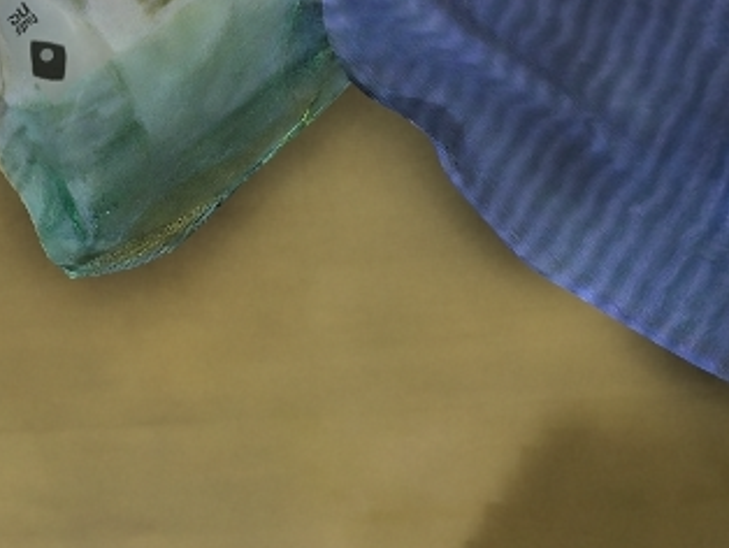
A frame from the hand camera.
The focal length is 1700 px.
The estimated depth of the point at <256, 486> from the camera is 37.3cm.
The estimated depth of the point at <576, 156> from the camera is 38.3cm.
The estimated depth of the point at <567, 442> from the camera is 37.8cm.
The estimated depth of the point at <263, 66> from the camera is 35.6cm.
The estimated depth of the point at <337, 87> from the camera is 36.7cm.
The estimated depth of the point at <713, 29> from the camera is 38.3cm.
